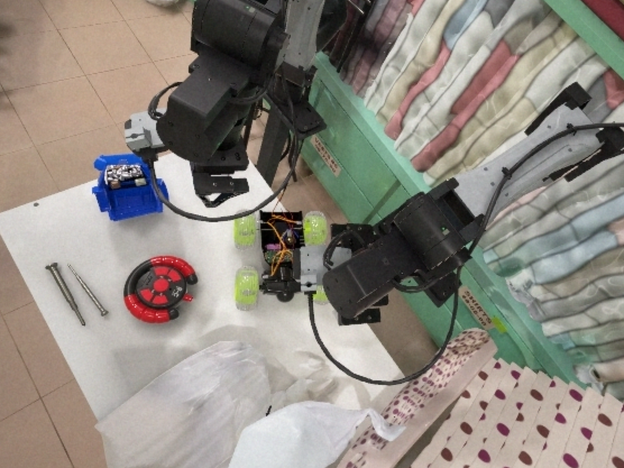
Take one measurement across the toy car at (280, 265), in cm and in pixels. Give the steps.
True size: about 16.3 cm
Edge pixels: (280, 212), (281, 302)
Size in pixels = sqrt((281 - 280)^2 + (302 - 212)^2) = 90 px
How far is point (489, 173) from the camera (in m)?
0.41
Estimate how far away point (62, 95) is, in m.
1.75
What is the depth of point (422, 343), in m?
1.78
